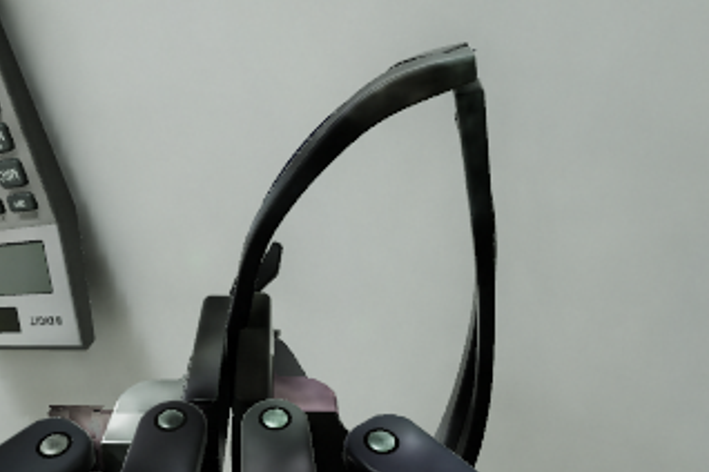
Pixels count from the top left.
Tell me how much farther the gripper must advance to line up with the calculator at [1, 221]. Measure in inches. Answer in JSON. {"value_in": 4.2}
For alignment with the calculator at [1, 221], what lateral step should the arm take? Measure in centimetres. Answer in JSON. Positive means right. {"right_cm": -10.3}
